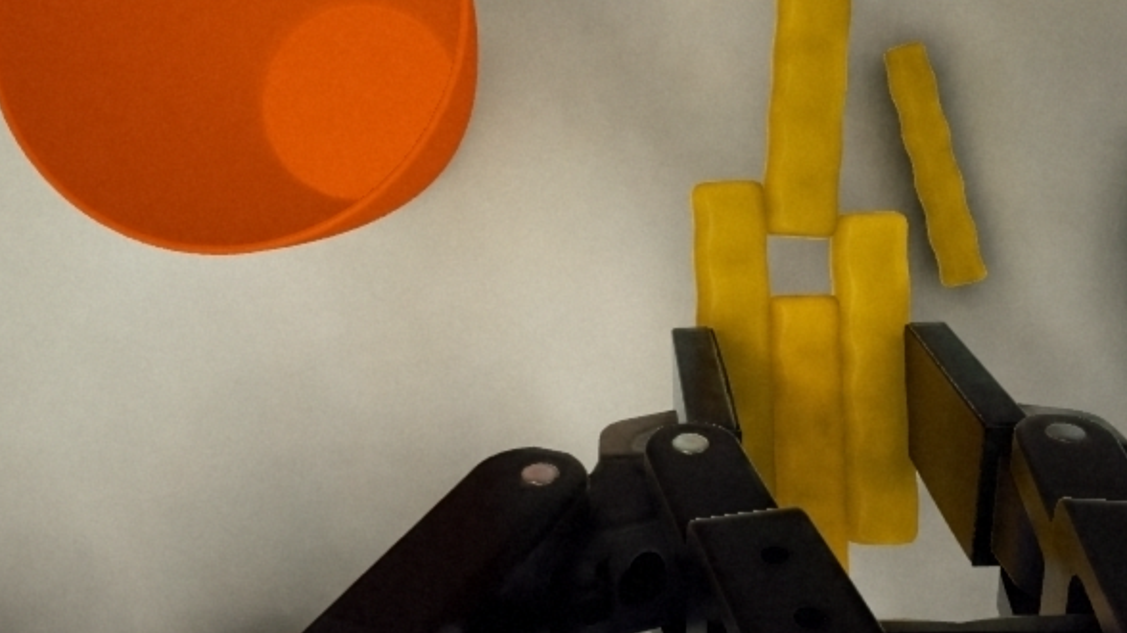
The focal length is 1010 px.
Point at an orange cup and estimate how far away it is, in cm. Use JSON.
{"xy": [171, 37], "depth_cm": 20.7}
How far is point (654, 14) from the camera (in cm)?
23.8
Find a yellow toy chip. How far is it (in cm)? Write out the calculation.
Position in the image: (880, 294)
Edges: (867, 213), (880, 544)
Span in pixels = sqrt((880 - 867)^2 + (544 - 213)^2) = 331 px
Actual span: about 5.3 cm
Distance from the camera = focal length * actual span / span in pixels = 1010 * 5.3 / 331 = 16.2 cm
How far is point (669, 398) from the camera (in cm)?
23.4
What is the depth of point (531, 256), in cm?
23.7
